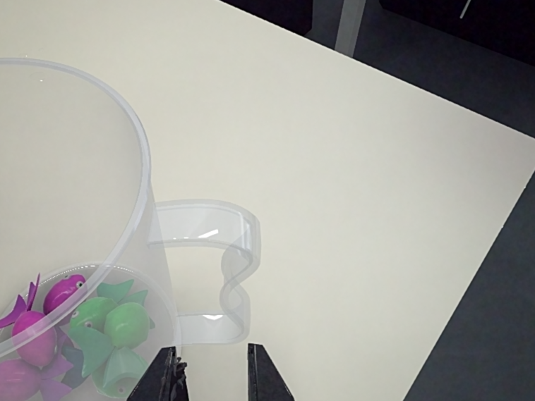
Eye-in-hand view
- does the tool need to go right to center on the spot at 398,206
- Yes.
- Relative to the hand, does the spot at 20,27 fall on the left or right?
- Left.
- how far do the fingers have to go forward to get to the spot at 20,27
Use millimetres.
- Around 278 mm.
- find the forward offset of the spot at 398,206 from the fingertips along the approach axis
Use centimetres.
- Around 11.6 cm.
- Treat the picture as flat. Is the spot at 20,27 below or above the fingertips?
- Above.
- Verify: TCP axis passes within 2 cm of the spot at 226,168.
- No.
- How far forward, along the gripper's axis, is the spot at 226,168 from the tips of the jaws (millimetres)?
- Around 144 mm.
